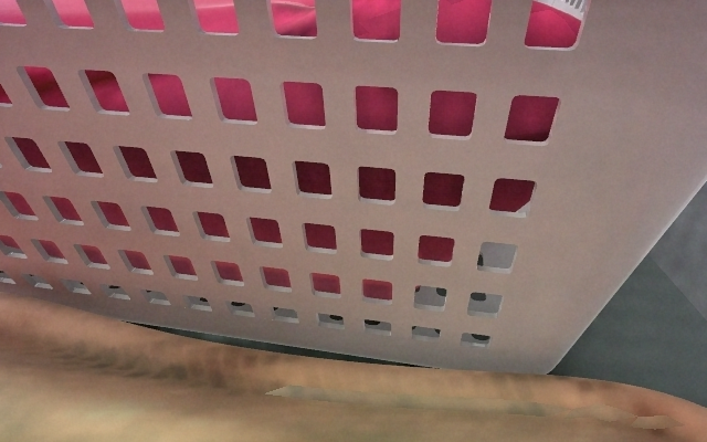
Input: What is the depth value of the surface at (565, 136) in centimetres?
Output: 6.7 cm
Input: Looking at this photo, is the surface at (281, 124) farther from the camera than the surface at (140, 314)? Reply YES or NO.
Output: NO
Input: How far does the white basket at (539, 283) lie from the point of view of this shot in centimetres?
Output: 8.9 cm
